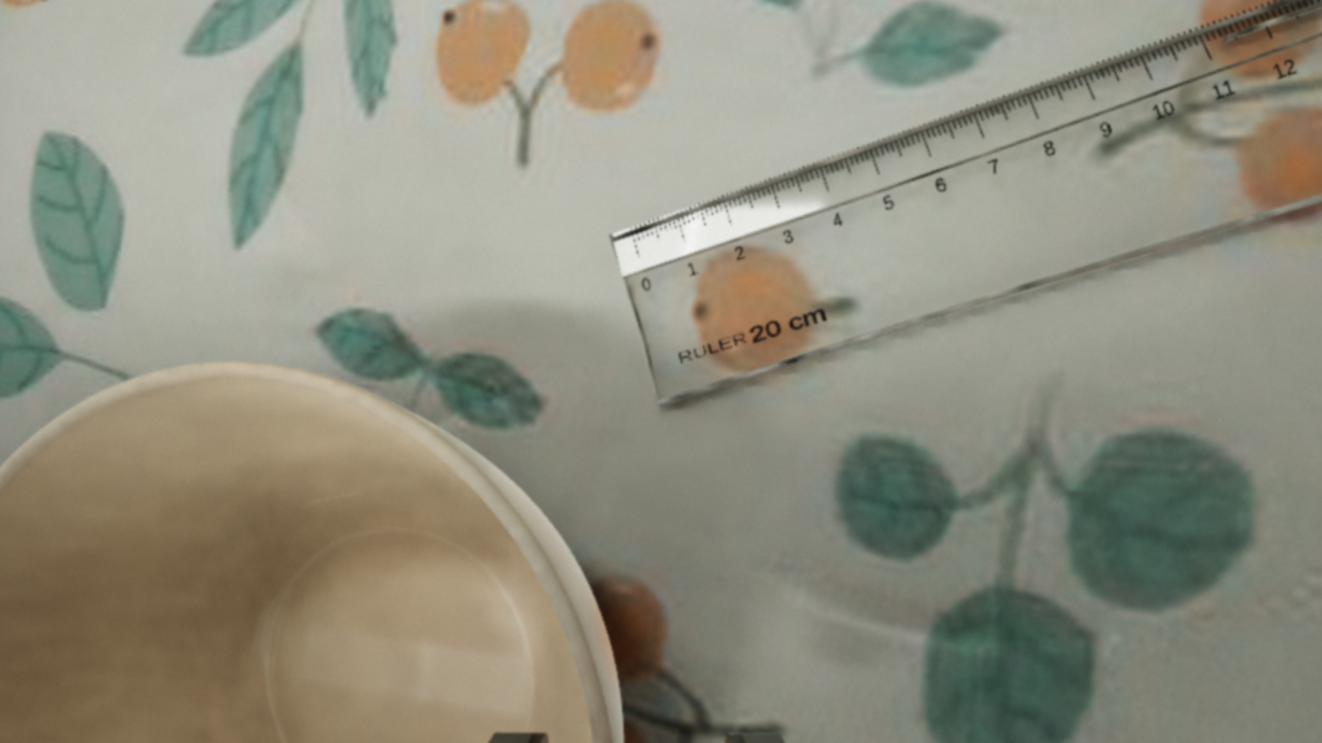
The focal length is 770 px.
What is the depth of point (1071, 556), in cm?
14.2
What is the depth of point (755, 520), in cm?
15.4
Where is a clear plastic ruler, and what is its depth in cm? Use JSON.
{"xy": [1296, 103], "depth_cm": 13.4}
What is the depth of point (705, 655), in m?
0.155
